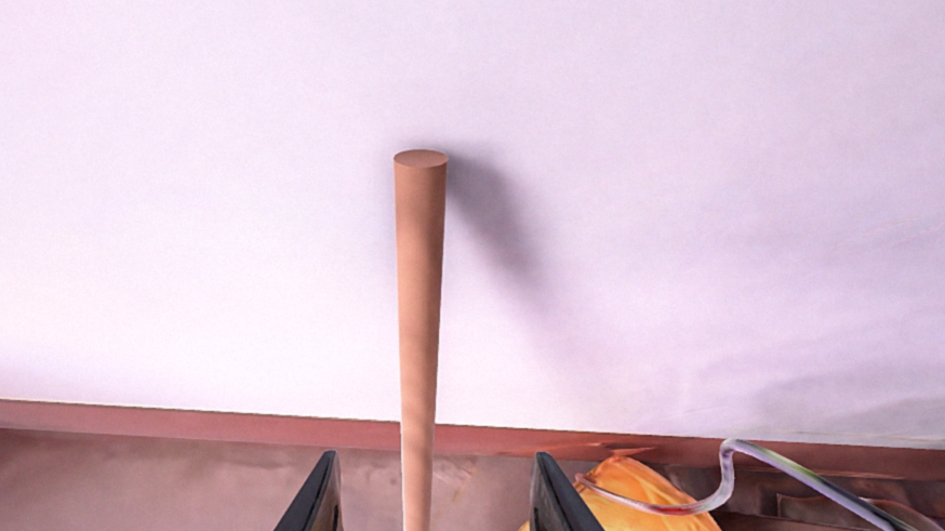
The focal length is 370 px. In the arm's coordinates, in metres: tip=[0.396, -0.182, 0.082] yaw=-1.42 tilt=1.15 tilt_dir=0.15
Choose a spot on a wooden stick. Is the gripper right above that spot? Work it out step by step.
Wooden stick: pixel (421, 175)
Where the gripper would land: (428, 515)
Offset right in the image: about -0.004 m
Offset up in the image: about 0.071 m
Image right, in the arm's axes = (cos(yaw), sin(yaw)) = (cos(-1.42), sin(-1.42)) = (0.150, -0.989)
Image up, in the arm's axes = (-sin(yaw), cos(yaw)) = (0.989, 0.150)
Move = offset right * image right + offset up * image up = -0.004 * (0.150, -0.989) + 0.071 * (0.989, 0.150) = (0.070, 0.015) m
Goal = tip + move = (0.396, -0.182) + (0.070, 0.015) = (0.466, -0.167) m
Length of the move = sqrt(0.070^2 + 0.015^2) = 0.072 m
Lined up (within 0.02 m)? 0.072 >= 0.02, so no
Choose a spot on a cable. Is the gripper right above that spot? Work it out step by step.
Cable: pixel (771, 458)
Where the gripper would land: (428, 515)
Offset right in the image: about 0.182 m
Offset up in the image: about 0.022 m
Image right, in the arm's axes = (cos(yaw), sin(yaw)) = (cos(-1.42), sin(-1.42)) = (0.150, -0.989)
Image up, in the arm's axes = (-sin(yaw), cos(yaw)) = (0.989, 0.150)
Move = offset right * image right + offset up * image up = 0.182 * (0.150, -0.989) + 0.022 * (0.989, 0.150) = (0.049, -0.177) m
Goal = tip + move = (0.396, -0.182) + (0.049, -0.177) = (0.445, -0.359) m
Length of the move = sqrt(0.049^2 + (-0.177)^2) = 0.184 m
Lined up (within 0.02 m)? 0.184 >= 0.02, so no
